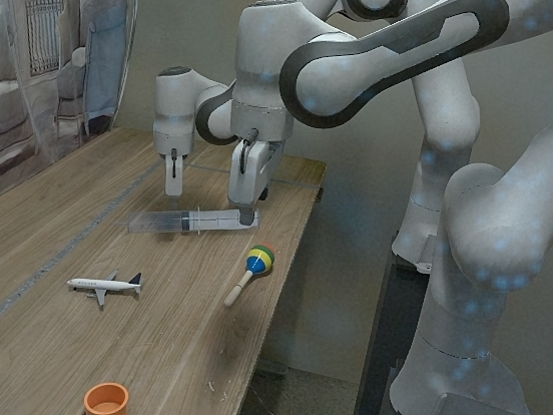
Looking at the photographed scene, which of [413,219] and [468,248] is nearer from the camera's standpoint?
[468,248]

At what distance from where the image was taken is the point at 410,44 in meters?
0.601

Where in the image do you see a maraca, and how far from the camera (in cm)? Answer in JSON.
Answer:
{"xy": [264, 257], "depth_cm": 118.4}

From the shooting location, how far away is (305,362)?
7.211ft

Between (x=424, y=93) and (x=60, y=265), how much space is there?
0.827 metres

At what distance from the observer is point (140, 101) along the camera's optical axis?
6.291ft

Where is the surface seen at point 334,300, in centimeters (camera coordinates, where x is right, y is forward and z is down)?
(20.9, 205.7, 33.6)

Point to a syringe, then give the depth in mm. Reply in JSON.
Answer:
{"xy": [136, 219], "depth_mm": 1279}

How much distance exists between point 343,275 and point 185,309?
1020mm

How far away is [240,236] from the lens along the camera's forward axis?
1.349m

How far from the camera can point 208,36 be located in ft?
5.824

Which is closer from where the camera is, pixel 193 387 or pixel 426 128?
pixel 193 387

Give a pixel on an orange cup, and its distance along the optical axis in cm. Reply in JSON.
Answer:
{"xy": [99, 408], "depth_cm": 83.9}

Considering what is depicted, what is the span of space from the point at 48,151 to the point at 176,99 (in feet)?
2.031

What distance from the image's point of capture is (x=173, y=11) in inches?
69.62

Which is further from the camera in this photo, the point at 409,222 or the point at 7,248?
the point at 409,222

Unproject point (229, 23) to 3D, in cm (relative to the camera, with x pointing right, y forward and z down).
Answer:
(-14.5, 174.4, -57.4)

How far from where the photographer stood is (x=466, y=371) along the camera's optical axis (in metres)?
0.818

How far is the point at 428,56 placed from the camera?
60.6cm

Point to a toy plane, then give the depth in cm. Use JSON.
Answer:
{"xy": [91, 284], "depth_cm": 107.7}

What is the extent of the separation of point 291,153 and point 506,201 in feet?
4.011
